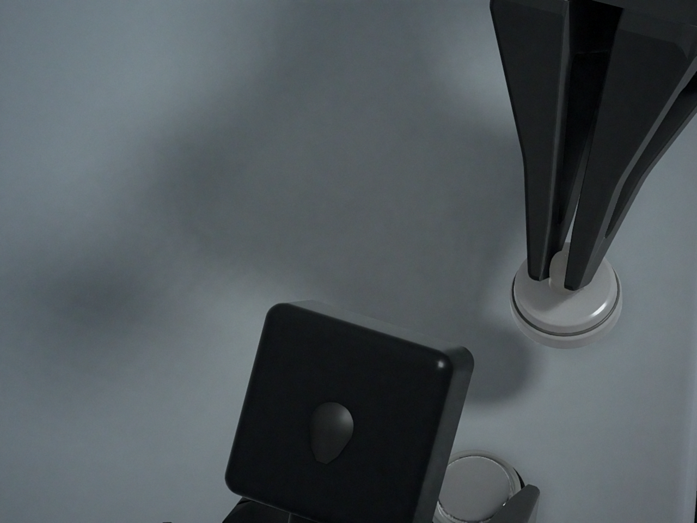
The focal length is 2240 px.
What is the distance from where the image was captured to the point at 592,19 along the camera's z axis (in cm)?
56.1

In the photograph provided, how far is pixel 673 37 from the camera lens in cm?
52.6

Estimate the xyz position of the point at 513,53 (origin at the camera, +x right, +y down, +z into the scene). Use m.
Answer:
(0.040, -0.051, 0.545)

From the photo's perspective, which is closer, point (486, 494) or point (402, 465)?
point (402, 465)

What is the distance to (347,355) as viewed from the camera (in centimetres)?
45.6

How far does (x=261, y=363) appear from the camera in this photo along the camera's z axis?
0.46 metres

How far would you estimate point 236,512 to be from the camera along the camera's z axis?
0.53 meters

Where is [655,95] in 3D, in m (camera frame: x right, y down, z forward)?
(0.073, -0.040, 0.534)

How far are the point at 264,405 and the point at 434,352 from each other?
0.125 feet

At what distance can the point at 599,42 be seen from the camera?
573mm

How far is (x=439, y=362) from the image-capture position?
451 mm

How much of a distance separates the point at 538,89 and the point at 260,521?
12.5cm

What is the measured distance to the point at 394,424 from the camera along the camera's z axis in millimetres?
453

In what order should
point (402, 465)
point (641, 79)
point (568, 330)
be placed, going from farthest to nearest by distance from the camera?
point (568, 330) > point (641, 79) > point (402, 465)

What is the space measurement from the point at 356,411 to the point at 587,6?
5.78 inches

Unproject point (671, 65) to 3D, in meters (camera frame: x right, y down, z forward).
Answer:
(0.076, -0.046, 0.529)

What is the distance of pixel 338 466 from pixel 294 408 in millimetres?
15

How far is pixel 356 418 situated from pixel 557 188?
130mm

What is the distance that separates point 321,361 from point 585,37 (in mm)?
141

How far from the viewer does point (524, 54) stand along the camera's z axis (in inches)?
21.42

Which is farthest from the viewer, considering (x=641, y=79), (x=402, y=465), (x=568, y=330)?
(x=568, y=330)

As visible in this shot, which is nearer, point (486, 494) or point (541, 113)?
point (541, 113)
